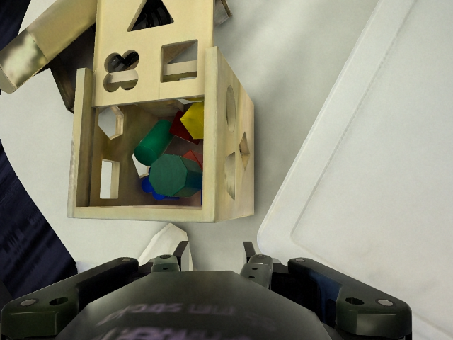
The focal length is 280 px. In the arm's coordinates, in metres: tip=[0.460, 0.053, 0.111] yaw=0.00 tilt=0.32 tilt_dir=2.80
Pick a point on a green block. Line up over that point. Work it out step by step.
Green block: pixel (184, 178)
Where the gripper would land: (259, 232)
Error right in the image ≈ -0.045 m
Error up in the image ≈ 0.058 m
Image right, in the arm's axes = (cos(yaw), sin(yaw)) = (cos(0.00), sin(0.00)) = (1.000, 0.000)
Image up, in the arm's axes = (-sin(yaw), cos(yaw)) = (0.000, 1.000)
Move = error right × image right + error up × image up = -0.045 × (1.000, 0.000) + 0.058 × (0.000, 1.000) = (-0.045, 0.058) m
Target = tip + move = (0.460, 0.053) + (-0.045, 0.058) = (0.415, 0.111) m
Length of the move = √((-0.045)² + 0.058²) = 0.073 m
Lined up to begin with (within 0.02 m)? 0.073 ≥ 0.02, so no
